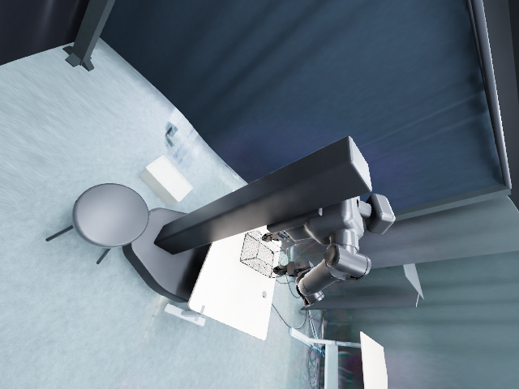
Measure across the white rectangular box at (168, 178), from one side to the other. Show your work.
Actual span: about 25.1 cm
Opposite edges: (154, 192), (177, 170)
Span in the image = sqrt((177 - 154)^2 + (192 - 170)^2) = 32 px
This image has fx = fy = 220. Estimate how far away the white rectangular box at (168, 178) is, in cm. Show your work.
Depth = focal length * actual span / span in the image = 220 * 25.1 / 32 = 172.6 cm
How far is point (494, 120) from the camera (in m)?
1.44
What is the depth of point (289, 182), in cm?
82.0
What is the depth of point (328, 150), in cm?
78.3
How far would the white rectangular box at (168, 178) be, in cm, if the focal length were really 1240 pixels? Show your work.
Depth = focal length * actual span / span in the image = 1240 * 25.1 / 32 = 972.6 cm
